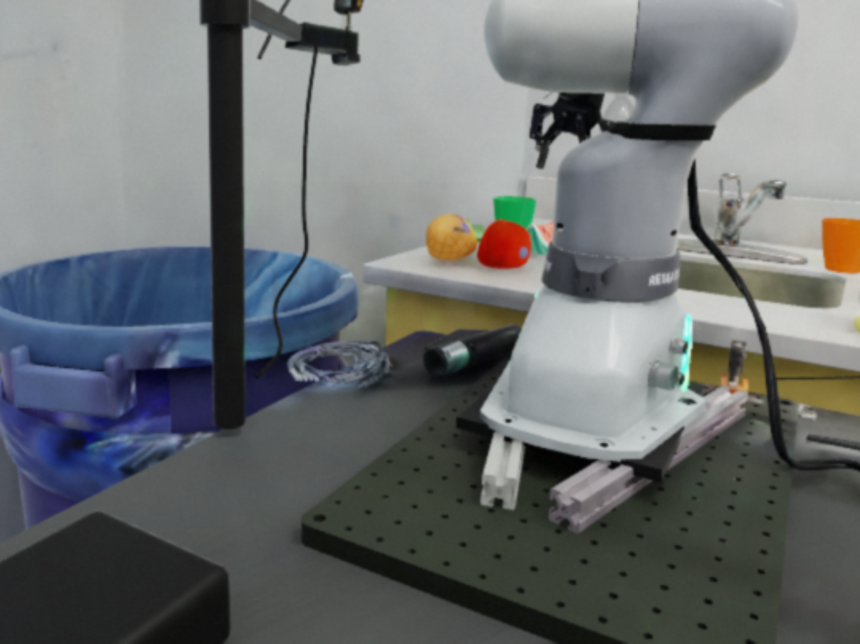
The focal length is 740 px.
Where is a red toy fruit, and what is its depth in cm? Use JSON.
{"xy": [501, 246], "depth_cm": 111.6}
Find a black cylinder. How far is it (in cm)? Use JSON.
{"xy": [460, 359], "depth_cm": 86.5}
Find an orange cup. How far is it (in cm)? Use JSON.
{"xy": [843, 251], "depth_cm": 115.5}
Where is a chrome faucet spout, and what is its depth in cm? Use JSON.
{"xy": [758, 195], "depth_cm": 114.8}
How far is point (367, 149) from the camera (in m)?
1.582
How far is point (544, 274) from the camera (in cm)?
68.2
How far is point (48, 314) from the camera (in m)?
1.244
